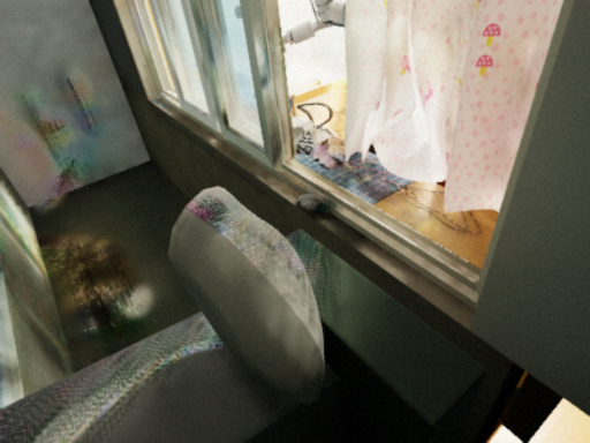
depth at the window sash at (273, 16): 4.4 feet
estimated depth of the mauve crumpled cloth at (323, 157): 5.6 feet
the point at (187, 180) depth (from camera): 9.2 feet
